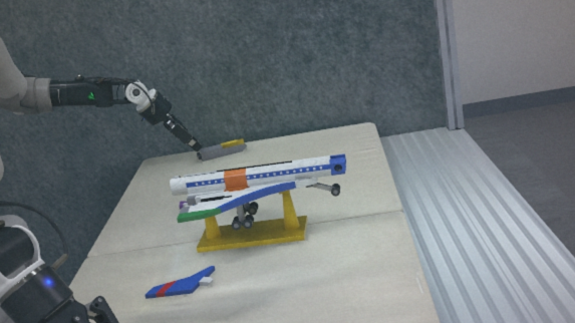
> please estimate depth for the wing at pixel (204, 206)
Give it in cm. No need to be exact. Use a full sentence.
In this image, the depth of the wing at pixel (204, 206) is roughly 125 cm.
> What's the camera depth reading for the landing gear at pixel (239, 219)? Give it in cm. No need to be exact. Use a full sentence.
From the viewpoint of this photo, the landing gear at pixel (239, 219) is 130 cm away.
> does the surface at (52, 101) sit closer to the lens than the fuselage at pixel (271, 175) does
No.
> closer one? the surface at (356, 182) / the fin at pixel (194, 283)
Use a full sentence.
Of the surface at (356, 182) and the fin at pixel (194, 283), the one in front from the camera's view is the fin at pixel (194, 283).
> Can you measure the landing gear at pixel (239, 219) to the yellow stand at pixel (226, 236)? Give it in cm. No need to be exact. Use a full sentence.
A straight line from the landing gear at pixel (239, 219) to the yellow stand at pixel (226, 236) would be 6 cm long.
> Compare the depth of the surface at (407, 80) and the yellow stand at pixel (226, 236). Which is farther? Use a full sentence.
Comparing the yellow stand at pixel (226, 236) and the surface at (407, 80), the more distant object is the surface at (407, 80).
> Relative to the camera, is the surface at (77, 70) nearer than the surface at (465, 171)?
No.
